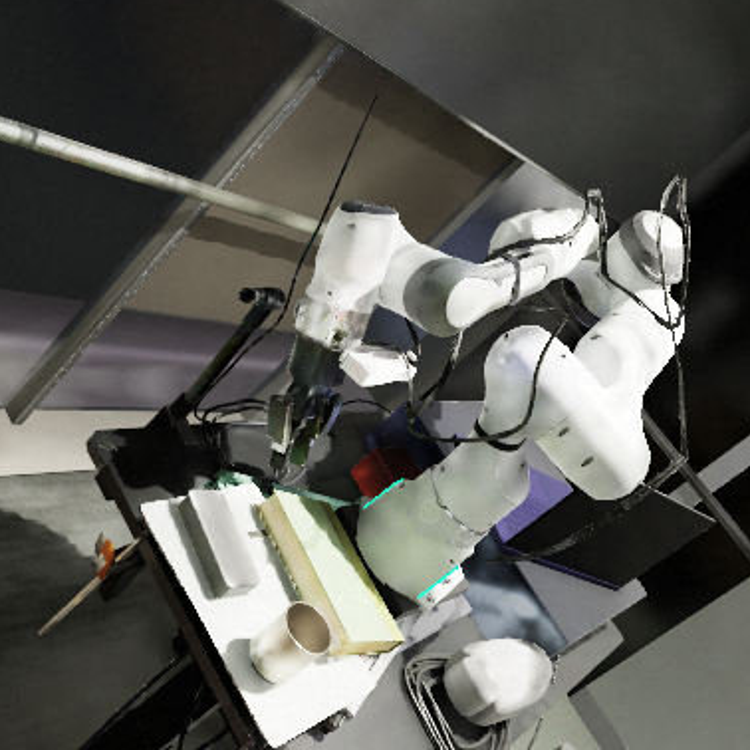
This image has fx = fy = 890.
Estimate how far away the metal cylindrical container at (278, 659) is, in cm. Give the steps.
Actual size ≈ 9.0 cm
Edge pixels: (258, 674), (322, 615)
Size in the image = √((322 − 258)² + (674 − 615)²) = 87 px
Distance from the camera = focal length × actual size ÷ size in the image = 890 × 9.0 ÷ 87 = 92.1 cm
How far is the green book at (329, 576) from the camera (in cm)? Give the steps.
Actual size ≈ 22.5 cm
Edge pixels: (287, 492), (369, 654)
Size in the image = √((369 − 287)² + (654 − 492)²) = 182 px
Distance from the camera = focal length × actual size ÷ size in the image = 890 × 22.5 ÷ 182 = 110.0 cm
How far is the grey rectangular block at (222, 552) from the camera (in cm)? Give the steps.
Actual size ≈ 13.1 cm
Edge pixels: (196, 490), (240, 594)
Size in the image = √((240 − 196)² + (594 − 490)²) = 113 px
Distance from the camera = focal length × actual size ÷ size in the image = 890 × 13.1 ÷ 113 = 103.2 cm
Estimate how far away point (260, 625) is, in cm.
100.3
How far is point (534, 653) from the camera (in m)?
1.277
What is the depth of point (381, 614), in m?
1.131
